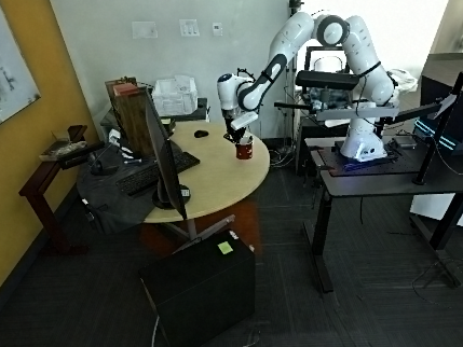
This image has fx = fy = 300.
[request] Exceeds 0.3m in width: the large black box located at [209, 286]?
[reply] Yes
[request] Determine whether the white bin located at [181, 95] or the large black box located at [209, 286] is closer to the camera. Use a full sentence.
[reply] Between the white bin located at [181, 95] and the large black box located at [209, 286], the one that comes first in depth is the large black box.
[request] Kindly provide the distance between the white bin located at [181, 95] and the large black box located at [209, 286]. (Unit: metres) Use a full sentence.
[reply] The actual distance between the white bin located at [181, 95] and the large black box located at [209, 286] is close to 1.83m.
